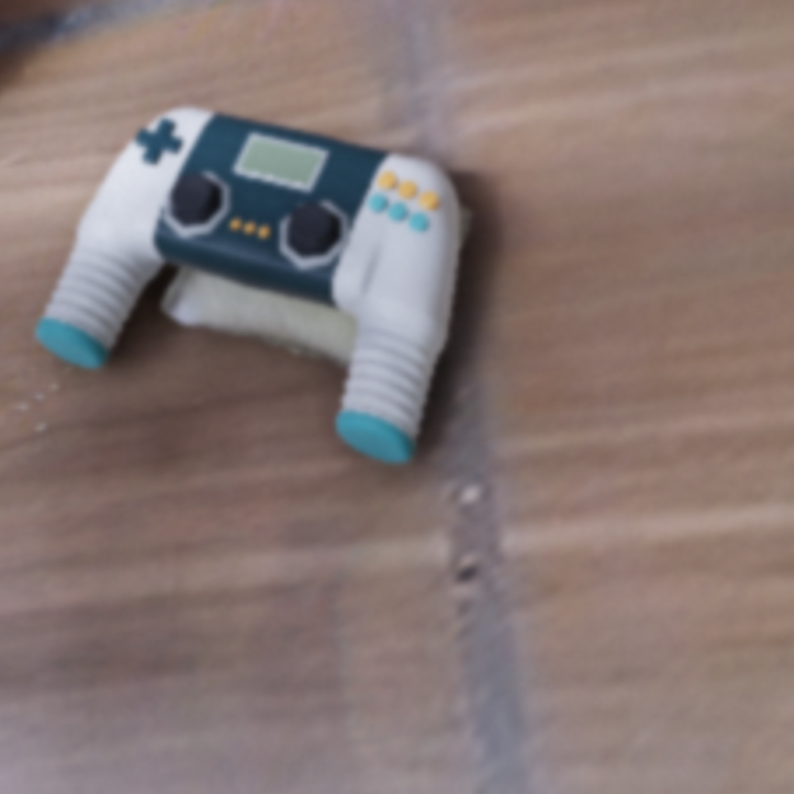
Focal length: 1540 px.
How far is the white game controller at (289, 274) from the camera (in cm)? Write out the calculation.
Real size ≈ 15.0 cm
Endpoints: (87, 211), (447, 324)
Size in the image = √((447 - 87)² + (324 - 211)²) = 377 px
Depth = focal length × real size / size in the image = 1540 × 15.0 / 377 = 61.3 cm
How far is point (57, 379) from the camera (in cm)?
62.4
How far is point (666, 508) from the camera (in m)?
0.54
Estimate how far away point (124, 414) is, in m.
0.61
